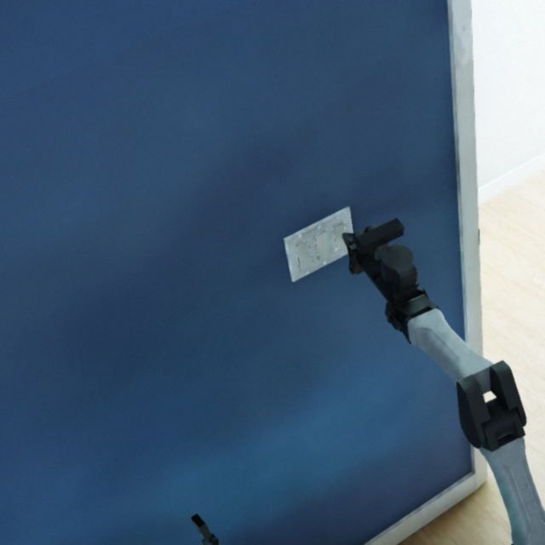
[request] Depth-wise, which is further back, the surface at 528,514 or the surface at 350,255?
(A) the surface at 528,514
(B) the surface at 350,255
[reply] B
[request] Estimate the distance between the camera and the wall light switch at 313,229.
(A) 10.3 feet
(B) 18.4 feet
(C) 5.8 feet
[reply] C
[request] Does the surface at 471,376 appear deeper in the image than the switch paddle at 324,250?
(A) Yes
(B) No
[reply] B
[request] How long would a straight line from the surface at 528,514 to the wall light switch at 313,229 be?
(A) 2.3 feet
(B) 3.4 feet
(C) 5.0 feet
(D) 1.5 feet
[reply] A
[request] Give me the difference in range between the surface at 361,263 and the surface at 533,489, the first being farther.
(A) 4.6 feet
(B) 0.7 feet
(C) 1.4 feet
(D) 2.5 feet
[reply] B
